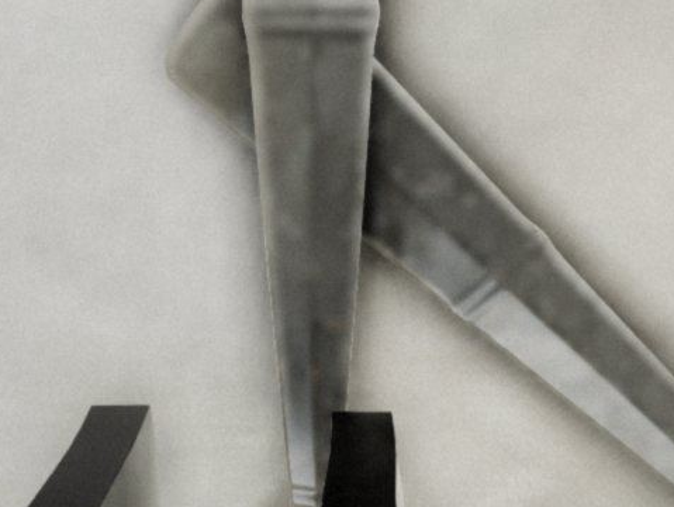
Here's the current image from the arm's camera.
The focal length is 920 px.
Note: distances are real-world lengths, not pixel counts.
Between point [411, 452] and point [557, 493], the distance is 24 millimetres.
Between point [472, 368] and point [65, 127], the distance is 65 millimetres.
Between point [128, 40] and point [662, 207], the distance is 74 millimetres.
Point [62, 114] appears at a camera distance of 121 millimetres.
